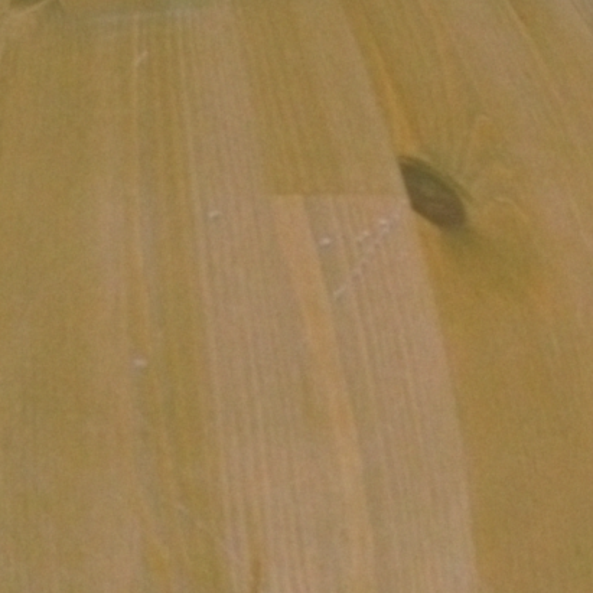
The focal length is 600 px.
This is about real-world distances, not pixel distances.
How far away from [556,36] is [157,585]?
295mm

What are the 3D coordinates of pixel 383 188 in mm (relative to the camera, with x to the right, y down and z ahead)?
(29, -37, 200)

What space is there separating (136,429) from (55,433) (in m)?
0.022

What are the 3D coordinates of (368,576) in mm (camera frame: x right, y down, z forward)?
(21, 72, 145)

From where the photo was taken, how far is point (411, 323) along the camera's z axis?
180mm

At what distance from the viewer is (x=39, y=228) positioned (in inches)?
6.87

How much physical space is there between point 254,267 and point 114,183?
0.175 ft

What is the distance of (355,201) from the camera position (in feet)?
0.643

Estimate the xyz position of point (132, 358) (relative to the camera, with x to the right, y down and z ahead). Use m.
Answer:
(-0.045, 0.017, 0.161)

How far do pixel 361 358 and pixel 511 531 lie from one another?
67 millimetres

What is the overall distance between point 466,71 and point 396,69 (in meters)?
0.033

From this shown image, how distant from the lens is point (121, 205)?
18.2 cm

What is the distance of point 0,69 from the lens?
0.204 metres

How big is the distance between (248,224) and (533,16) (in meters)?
0.202

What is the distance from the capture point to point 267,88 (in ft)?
0.699

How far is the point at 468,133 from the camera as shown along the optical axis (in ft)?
0.723

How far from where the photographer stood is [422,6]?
0.834 feet

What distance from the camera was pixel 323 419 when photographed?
16.2 cm
